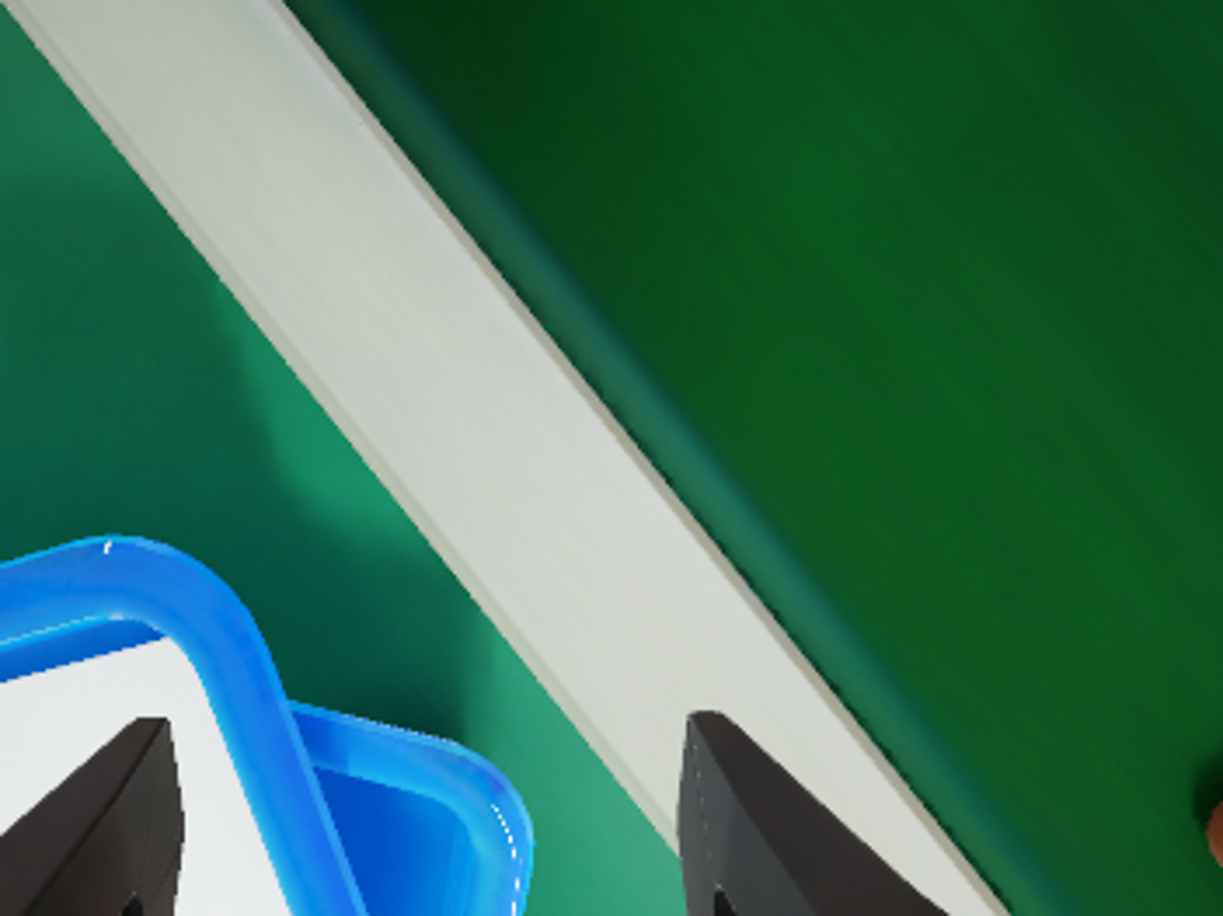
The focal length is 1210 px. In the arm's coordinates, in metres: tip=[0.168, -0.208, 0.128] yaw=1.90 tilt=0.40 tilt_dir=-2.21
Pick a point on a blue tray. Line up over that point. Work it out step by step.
Blue tray: at (221, 642)
Where the gripper would land: (579, 496)
Gap right in the picture ≈ -0.041 m
Gap up in the picture ≈ -0.008 m
Picture right, in the arm's axes = (cos(yaw), sin(yaw)) = (cos(1.90), sin(1.90)) = (-0.323, 0.946)
Picture up, in the arm's axes = (-sin(yaw), cos(yaw)) = (-0.946, -0.323)
Move = gap right · picture right + gap up · picture up = -0.041 · (-0.323, 0.946) + (-0.008) · (-0.946, -0.323) = (0.021, -0.036) m
New position = tip + move = (0.168, -0.208) + (0.021, -0.036) = (0.189, -0.244) m
Length of the move = √(0.021² + (-0.036)²) = 0.042 m
Lined up to begin with (within 0.02 m)? 0.042 ≥ 0.02, so no
